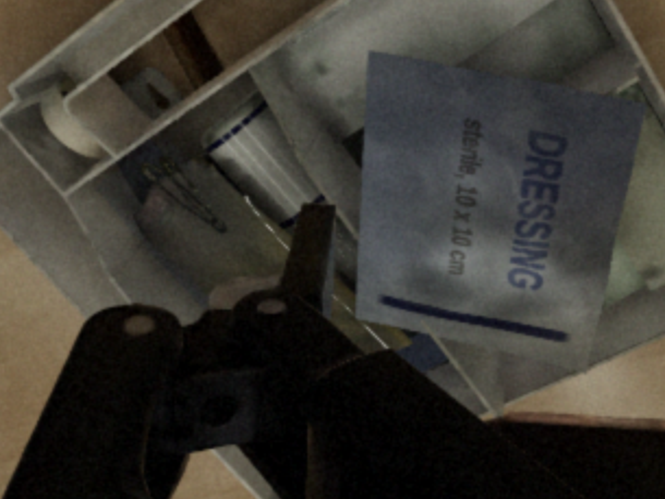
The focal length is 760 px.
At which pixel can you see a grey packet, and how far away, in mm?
(476,258), 245 mm

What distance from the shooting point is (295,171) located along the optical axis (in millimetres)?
268

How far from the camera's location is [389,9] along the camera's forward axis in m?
0.246

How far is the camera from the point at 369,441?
0.090 metres

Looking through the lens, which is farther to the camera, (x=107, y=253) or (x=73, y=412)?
(x=107, y=253)

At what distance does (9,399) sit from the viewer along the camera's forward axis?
15.71 inches

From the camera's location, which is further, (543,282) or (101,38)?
(101,38)

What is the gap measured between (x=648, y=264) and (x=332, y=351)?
7.98 inches

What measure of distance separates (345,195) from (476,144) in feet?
0.172

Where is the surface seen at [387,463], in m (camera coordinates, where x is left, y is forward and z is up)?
(-0.007, 0.089, -0.025)

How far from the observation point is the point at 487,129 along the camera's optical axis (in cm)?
22.5

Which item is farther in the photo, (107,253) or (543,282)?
(107,253)

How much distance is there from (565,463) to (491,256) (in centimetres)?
15.4

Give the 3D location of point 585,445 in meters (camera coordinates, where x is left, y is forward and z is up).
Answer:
(-0.032, 0.096, -0.025)

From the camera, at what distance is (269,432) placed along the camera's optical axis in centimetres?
12.1

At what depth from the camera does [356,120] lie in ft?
0.877

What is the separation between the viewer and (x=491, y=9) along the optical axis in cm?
23.9

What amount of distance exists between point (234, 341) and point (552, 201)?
0.476ft
